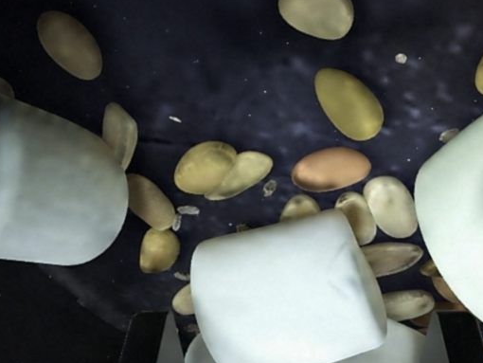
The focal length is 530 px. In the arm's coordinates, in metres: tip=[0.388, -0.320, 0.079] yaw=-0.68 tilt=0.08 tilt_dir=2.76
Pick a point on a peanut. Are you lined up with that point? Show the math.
Peanut: at (86, 62)
Spot straight below the gripper: (309, 254)
Gap right in the image ≈ -0.038 m
Gap up in the image ≈ 0.047 m
Image right, in the arm's axes = (cos(yaw), sin(yaw)) = (cos(-0.68), sin(-0.68)) = (0.778, -0.629)
Image up, in the arm's axes = (-sin(yaw), cos(yaw)) = (0.629, 0.778)
Move = gap right * image right + gap up * image up = -0.038 * (0.778, -0.629) + 0.047 * (0.629, 0.778) = (0.000, 0.060) m
Target = tip + move = (0.388, -0.320) + (0.000, 0.060) = (0.388, -0.260) m
Length of the move = sqrt(0.000^2 + 0.060^2) = 0.060 m
Lined up (within 0.02 m)? 0.060 >= 0.02, so no
